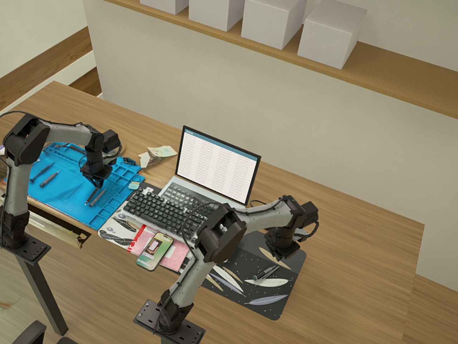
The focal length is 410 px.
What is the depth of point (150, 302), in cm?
128.8
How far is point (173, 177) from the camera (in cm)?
164.7
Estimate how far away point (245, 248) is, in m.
1.484
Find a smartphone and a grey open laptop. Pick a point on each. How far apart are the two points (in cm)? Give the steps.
Smartphone: at (153, 252), depth ≈ 141.4 cm
Grey open laptop: at (203, 153), depth ≈ 156.2 cm
Gap in the image plane ≈ 38.2 cm
Depth gap = 156.2 − 141.4 = 14.8 cm
Straight-line distance = √(gap in the image plane² + depth gap²) = √(38.2² + 14.8²) = 41.0 cm
